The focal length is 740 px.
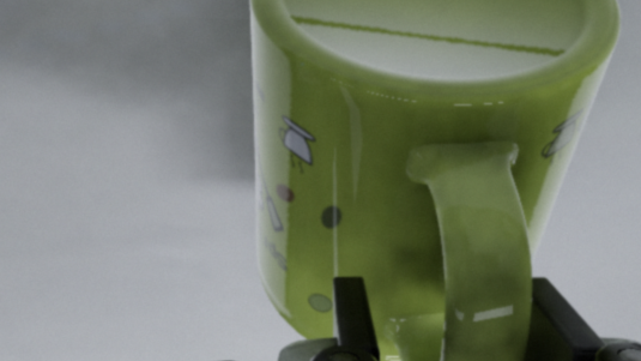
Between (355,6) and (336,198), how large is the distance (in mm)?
43

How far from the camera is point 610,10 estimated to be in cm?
16.8

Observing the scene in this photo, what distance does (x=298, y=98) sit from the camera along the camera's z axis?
159 mm

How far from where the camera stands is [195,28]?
22.9cm

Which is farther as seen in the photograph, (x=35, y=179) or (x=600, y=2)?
(x=35, y=179)

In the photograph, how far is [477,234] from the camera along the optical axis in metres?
0.141

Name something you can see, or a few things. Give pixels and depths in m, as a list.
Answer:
- green cup [434,62]: 0.156 m

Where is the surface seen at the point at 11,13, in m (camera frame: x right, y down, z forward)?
(-0.093, -0.050, 0.223)

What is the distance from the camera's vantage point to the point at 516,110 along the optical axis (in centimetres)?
14.8

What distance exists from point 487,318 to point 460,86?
1.77 inches

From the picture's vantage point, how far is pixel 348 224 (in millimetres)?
174

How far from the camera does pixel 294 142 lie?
169mm

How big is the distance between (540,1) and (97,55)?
13.5 cm

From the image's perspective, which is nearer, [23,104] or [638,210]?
[23,104]

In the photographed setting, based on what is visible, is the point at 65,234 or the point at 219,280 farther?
the point at 219,280

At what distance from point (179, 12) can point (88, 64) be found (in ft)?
0.120

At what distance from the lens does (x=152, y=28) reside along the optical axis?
0.228m

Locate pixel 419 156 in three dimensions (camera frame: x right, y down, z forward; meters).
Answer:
(0.020, -0.005, 0.153)
